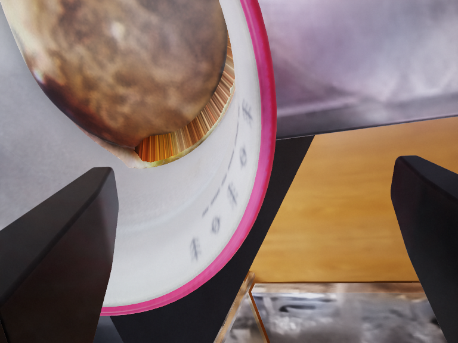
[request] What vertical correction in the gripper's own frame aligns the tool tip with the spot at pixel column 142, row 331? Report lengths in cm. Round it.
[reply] The up/down move of the end effector in its own frame that lines it up with the spot at pixel column 142, row 331 is 25 cm down.
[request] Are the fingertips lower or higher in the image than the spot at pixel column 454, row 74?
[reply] In the image, the fingertips appear lower than the spot at pixel column 454, row 74.
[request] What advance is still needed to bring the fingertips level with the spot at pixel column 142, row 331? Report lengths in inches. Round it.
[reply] Along the tool axis, the spot at pixel column 142, row 331 sits beyond the tool tip by 8 in.
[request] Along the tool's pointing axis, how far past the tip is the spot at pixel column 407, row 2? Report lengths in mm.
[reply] Projected onto the approach axis, the distance from the fingertips to the spot at pixel column 407, row 2 comes to 104 mm.
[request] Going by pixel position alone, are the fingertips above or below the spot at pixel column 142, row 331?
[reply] In the image, the fingertips are above the spot at pixel column 142, row 331.
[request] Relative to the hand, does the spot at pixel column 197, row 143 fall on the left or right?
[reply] From the hand's current position, the spot at pixel column 197, row 143 is to the left.
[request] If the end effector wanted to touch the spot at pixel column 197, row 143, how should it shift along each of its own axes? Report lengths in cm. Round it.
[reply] In the end effector's frame, the offset from the fingertips to the spot at pixel column 197, row 143 is 2 cm left, 4 cm down and 10 cm forward.
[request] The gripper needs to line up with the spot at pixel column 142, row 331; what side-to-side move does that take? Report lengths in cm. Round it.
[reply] Taken left-right from the claw, the spot at pixel column 142, row 331 is located 7 cm left.
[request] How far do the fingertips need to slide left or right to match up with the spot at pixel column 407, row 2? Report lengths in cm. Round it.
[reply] Relative to the jaws, the side-to-side position of the spot at pixel column 407, row 2 is 7 cm right.
